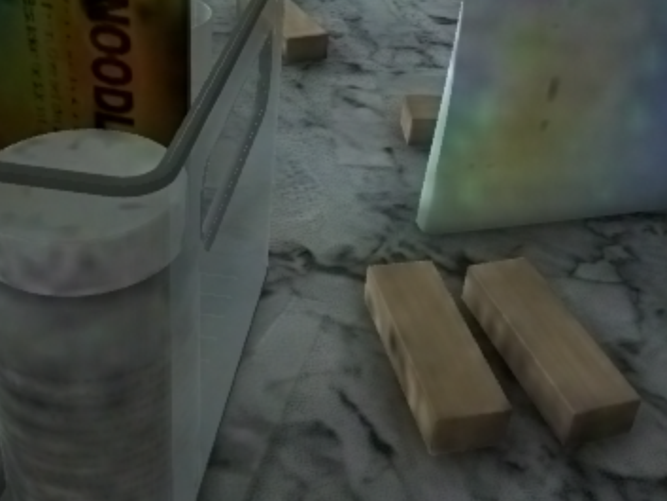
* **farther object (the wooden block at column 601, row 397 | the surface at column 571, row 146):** surface at column 571, row 146
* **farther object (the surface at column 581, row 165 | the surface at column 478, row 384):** surface at column 581, row 165
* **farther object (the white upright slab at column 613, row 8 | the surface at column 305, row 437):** white upright slab at column 613, row 8
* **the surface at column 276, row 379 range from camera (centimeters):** 29.9
